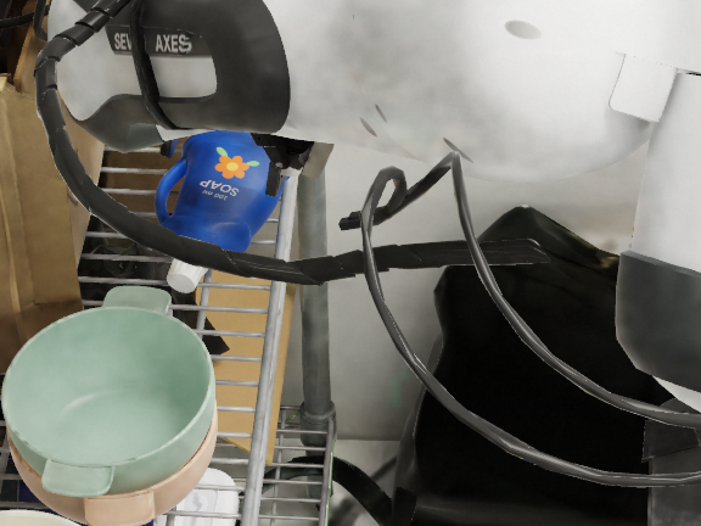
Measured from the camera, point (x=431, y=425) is 1.92 meters away.
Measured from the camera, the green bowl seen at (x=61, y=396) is 1.27 meters away.
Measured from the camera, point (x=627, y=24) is 0.74 meters away.
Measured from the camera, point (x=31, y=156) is 1.23 meters away.
